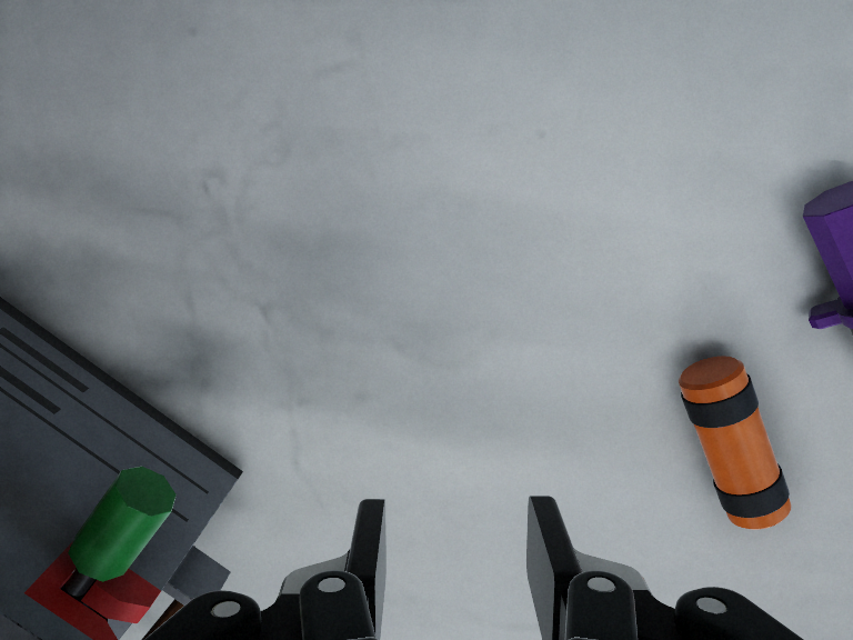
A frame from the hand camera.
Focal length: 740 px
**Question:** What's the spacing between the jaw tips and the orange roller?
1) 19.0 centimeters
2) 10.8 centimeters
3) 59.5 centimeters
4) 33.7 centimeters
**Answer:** 2

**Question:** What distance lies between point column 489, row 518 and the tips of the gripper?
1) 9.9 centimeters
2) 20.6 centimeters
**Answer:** 1

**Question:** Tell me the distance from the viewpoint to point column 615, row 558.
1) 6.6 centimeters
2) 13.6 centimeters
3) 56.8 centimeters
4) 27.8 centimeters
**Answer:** 4

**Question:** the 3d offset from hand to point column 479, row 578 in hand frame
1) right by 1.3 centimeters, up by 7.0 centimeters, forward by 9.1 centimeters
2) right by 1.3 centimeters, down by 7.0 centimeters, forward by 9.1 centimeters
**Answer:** 2

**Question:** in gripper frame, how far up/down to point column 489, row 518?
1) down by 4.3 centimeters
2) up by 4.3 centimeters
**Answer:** 1

